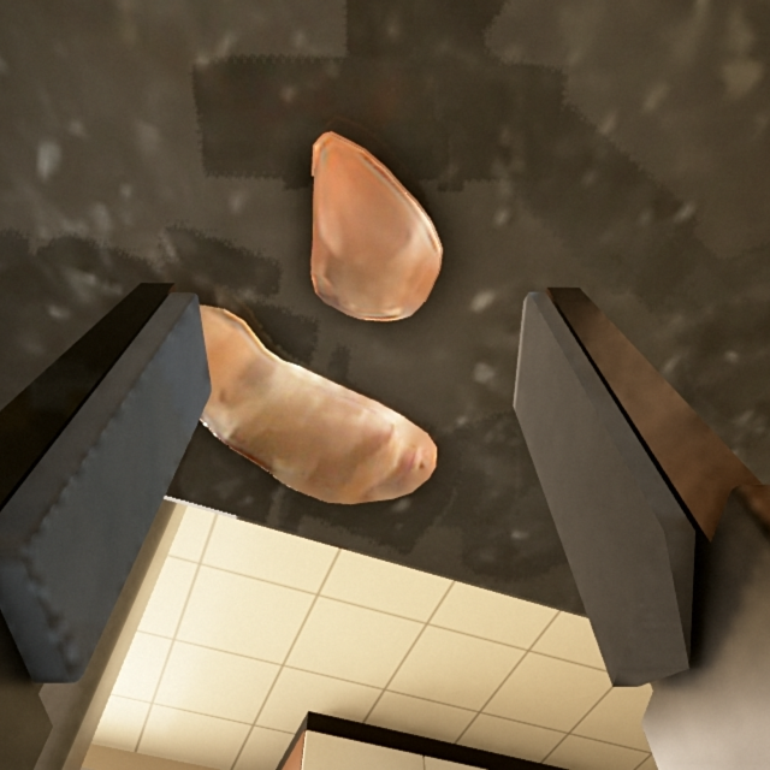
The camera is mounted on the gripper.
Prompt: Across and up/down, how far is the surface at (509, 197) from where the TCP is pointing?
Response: right 2.9 centimetres, up 0.4 centimetres

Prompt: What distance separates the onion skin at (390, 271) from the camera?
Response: 12.2 centimetres

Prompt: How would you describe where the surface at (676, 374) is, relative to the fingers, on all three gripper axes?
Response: right 7.4 centimetres, down 3.9 centimetres, forward 5.9 centimetres

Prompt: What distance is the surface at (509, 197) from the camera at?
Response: 12.8 centimetres

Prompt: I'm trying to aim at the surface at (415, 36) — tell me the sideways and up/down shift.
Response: right 0.9 centimetres, up 3.3 centimetres

